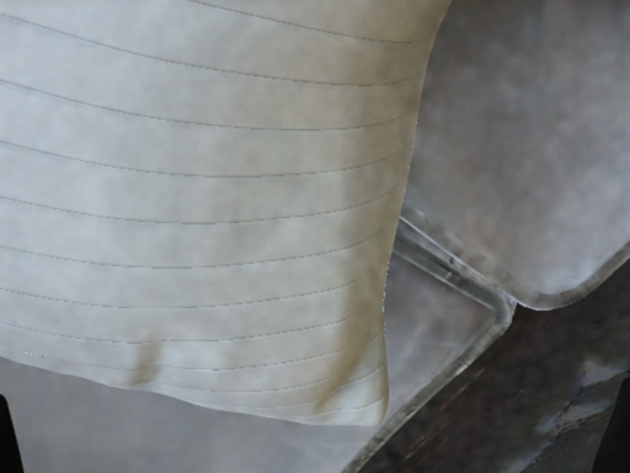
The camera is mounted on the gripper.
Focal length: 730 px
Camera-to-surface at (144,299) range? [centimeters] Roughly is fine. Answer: 19
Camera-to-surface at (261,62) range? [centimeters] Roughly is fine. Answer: 17
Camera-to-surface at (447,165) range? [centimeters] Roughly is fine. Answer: 33
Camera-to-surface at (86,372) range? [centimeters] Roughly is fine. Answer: 21
